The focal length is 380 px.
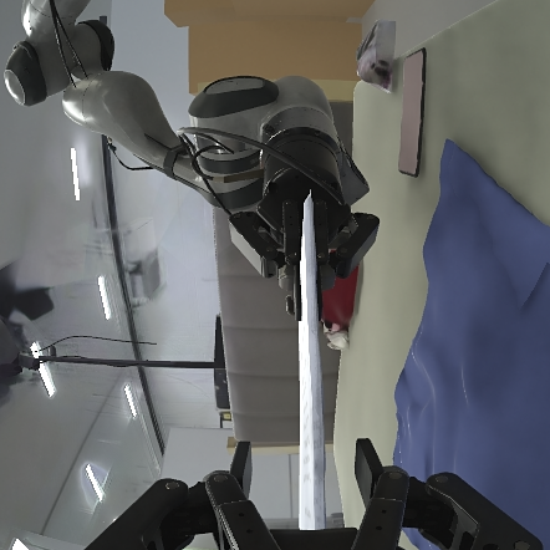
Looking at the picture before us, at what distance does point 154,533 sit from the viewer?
0.102 m

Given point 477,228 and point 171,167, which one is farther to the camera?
point 171,167

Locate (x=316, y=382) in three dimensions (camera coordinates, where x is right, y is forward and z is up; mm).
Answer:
(19, 173, -51)

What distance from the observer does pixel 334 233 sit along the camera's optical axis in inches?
12.48

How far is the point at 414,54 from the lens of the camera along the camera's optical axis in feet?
1.327

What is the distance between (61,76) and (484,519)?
2.412ft

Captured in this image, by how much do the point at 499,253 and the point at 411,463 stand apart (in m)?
0.304

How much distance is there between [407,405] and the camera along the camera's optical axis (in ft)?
1.551

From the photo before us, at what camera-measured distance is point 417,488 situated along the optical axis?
125mm

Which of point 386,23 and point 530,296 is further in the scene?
point 386,23

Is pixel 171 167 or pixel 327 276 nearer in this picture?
pixel 327 276

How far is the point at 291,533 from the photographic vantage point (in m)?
0.101

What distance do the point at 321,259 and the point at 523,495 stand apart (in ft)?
0.785

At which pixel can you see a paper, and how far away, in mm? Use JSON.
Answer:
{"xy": [314, 405], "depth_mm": 170}

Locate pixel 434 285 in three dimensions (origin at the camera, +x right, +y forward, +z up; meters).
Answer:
(0.180, 0.401, -0.011)

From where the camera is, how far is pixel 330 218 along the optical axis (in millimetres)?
317

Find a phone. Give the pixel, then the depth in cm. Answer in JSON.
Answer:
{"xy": [410, 83], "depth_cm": 43.4}

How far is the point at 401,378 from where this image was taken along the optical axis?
504mm

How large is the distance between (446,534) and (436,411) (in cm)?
28.3
